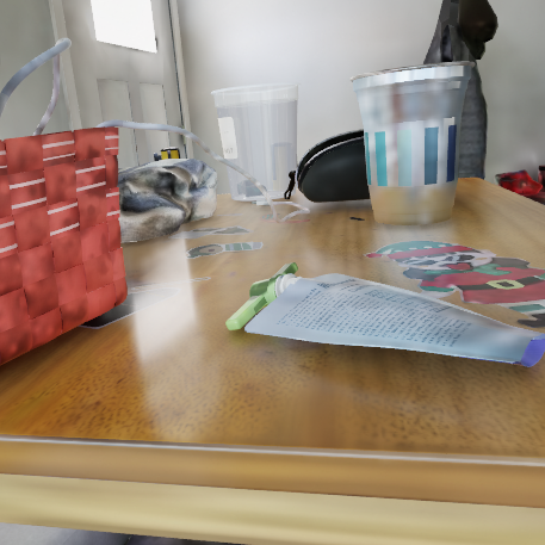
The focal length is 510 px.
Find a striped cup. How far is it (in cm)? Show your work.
Position in the image: (417, 131)
Opposite edges: (411, 65), (431, 223)
Span in pixels = √((431 - 411)² + (223 - 65)²) = 159 px
Actual span ≈ 12.4 cm
Distance = focal length × actual span / span in pixels = 510 × 12.4 / 159 = 39.8 cm
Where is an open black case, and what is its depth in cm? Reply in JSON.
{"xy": [322, 173], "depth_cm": 52.7}
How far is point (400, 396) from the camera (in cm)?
16.9
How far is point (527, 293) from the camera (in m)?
0.247
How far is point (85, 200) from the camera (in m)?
0.239
